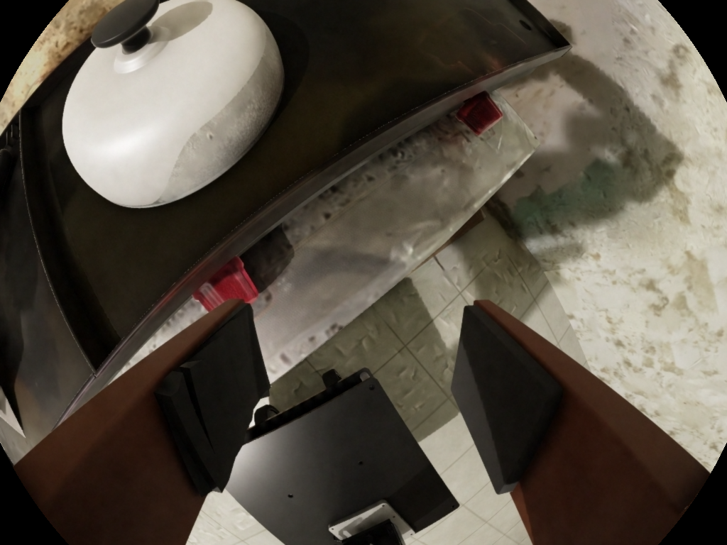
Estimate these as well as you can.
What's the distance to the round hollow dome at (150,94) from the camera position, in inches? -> About 3.2 inches.
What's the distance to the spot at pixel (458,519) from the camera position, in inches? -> About 36.9 inches.
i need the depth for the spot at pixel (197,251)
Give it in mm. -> About 135 millimeters.
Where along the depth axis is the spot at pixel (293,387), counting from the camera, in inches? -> About 34.7 inches.
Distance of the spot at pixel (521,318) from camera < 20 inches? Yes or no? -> No.
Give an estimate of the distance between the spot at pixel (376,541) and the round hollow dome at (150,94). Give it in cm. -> About 84.0 centimeters.
